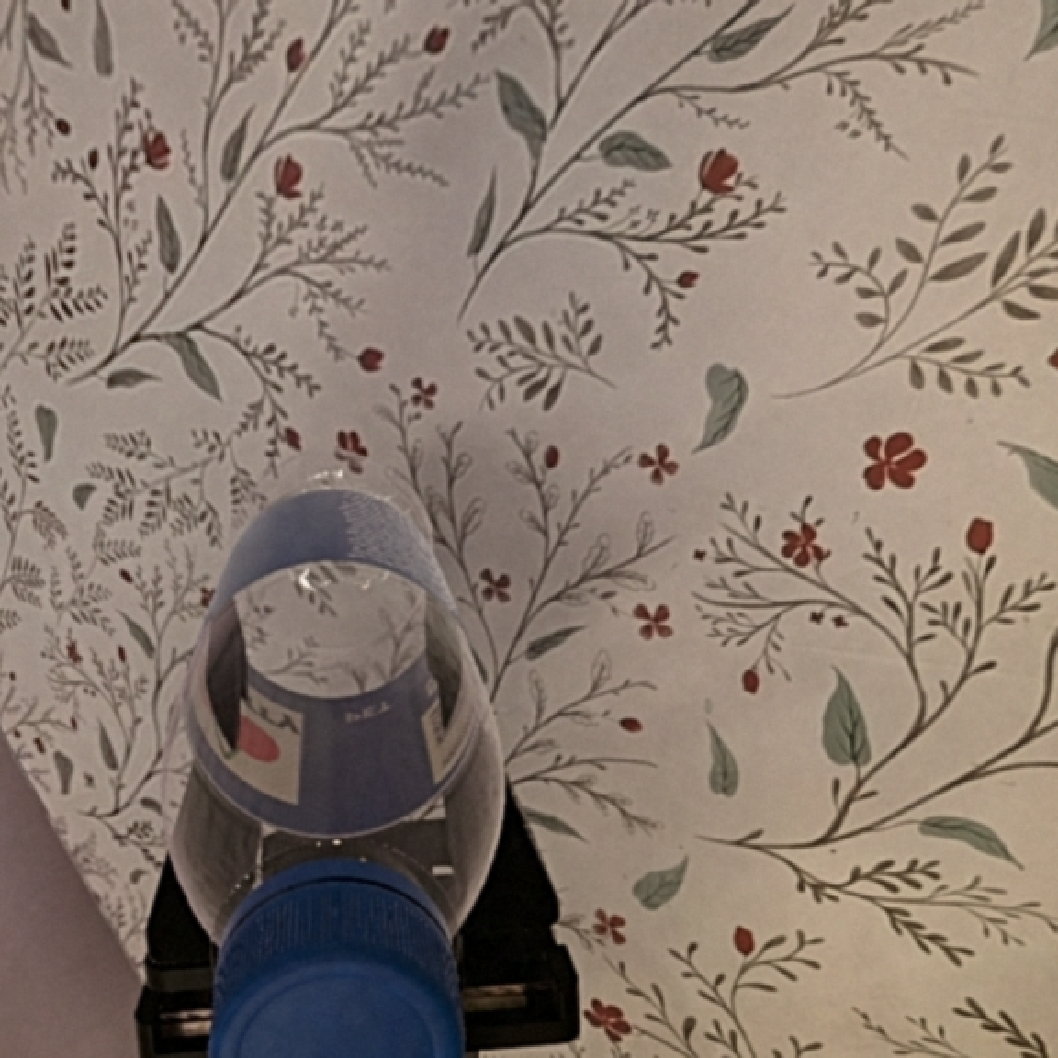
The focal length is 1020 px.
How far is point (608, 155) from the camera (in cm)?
30.4
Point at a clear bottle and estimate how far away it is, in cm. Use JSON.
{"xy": [292, 722], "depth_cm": 14.9}
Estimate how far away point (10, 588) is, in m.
0.604
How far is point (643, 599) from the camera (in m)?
0.341
